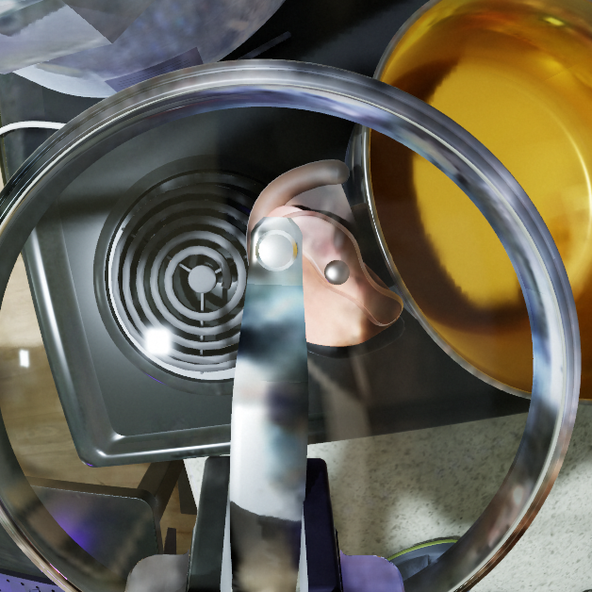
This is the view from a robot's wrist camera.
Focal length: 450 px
<question>please estimate depth for the spot at <322, 507>
Use m.</question>
<answer>0.085 meters.</answer>
<question>Camera-to-spot at <266, 6> range? Use m.</question>
<answer>0.258 meters.</answer>
<question>Which object, the spot at <532, 139> or the spot at <514, 207>, has more distance to the camera?</question>
<answer>The spot at <532, 139>.</answer>
<question>For this image, determine the depth of the spot at <509, 125>. Use m.</question>
<answer>0.313 meters.</answer>
<question>What's the z-distance of the spot at <247, 533> from the camera? Use m.</question>
<answer>0.087 meters.</answer>
<question>the depth at the spot at <274, 343>? Use m.</question>
<answer>0.093 meters.</answer>
